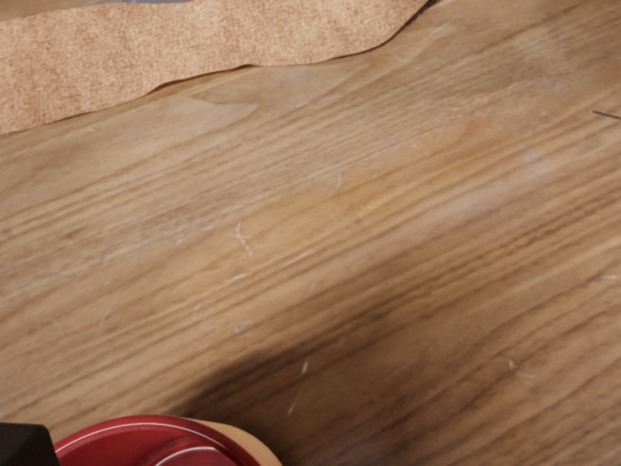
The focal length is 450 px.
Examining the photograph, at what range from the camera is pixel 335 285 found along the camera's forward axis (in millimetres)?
216

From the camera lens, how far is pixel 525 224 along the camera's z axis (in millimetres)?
228

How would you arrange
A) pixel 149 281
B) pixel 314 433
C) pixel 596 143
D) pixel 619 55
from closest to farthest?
1. pixel 314 433
2. pixel 149 281
3. pixel 596 143
4. pixel 619 55

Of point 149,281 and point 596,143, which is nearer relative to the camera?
point 149,281

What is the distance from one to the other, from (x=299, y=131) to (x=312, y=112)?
0.047 feet

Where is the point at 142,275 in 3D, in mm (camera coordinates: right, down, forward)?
(-82, 21, 218)

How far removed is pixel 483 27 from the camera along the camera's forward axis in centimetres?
27.6

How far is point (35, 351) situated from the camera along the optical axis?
205 millimetres

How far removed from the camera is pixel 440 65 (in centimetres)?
26.5

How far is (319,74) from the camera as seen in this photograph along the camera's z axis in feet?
0.86

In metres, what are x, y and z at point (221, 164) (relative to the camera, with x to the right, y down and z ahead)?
(-0.048, -0.037, 0.241)

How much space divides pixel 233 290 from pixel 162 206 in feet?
0.19

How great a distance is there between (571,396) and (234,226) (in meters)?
0.17

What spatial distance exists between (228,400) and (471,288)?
0.12m

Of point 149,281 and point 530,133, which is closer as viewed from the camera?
point 149,281

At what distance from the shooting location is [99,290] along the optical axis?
0.22 meters

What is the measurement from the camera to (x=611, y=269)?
220 millimetres

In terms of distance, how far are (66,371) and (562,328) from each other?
0.23 meters

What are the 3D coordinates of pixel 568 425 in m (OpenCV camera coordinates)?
(0.112, 0.084, 0.194)

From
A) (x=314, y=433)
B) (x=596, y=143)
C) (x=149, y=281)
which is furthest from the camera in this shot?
(x=596, y=143)

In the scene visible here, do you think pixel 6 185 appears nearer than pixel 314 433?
No

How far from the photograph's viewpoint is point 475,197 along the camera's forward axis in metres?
0.23

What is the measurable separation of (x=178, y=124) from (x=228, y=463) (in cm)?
17.4
